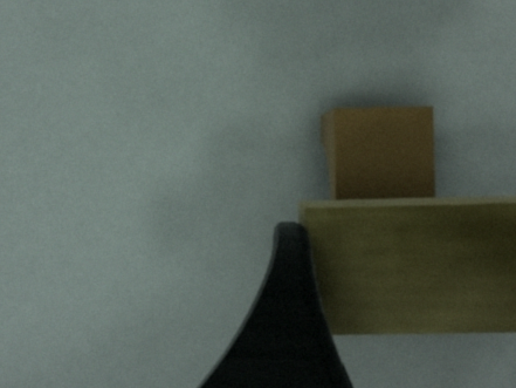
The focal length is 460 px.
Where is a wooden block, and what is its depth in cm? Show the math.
Position in the image: (392, 279)
Edge pixels: (436, 198), (438, 333)
Apparent size = √((438 − 436)² + (333 − 198)²) = 135 px
Physical size ≈ 2.9 cm
Depth = focal length × physical size / apparent size = 460 × 2.9 / 135 = 9.9 cm
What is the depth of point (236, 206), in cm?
16.3
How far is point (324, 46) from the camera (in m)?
0.16
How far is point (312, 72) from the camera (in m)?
0.16
